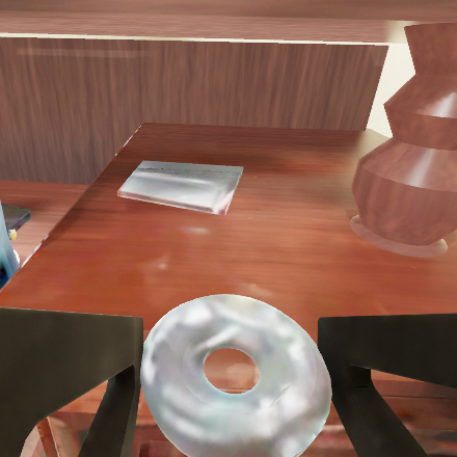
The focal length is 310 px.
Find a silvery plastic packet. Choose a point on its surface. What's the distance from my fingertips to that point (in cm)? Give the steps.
Where the fingertips would meet: pixel (230, 343), depth ~ 8.5 cm
Silvery plastic packet: pixel (222, 183), depth ~ 24.3 cm
Ahead = object depth - fingertip depth = 24.3 - 8.5 = 15.8 cm
Right of the fingertips ~ 1.8 cm
Down from the fingertips ~ -5.5 cm
Straight-line distance = sqrt(ahead**2 + right**2 + down**2) = sqrt(15.8**2 + 1.8**2 + (-5.5)**2) = 16.8 cm
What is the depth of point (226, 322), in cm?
9.5
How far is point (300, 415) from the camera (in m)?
0.066
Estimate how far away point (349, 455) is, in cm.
13.7
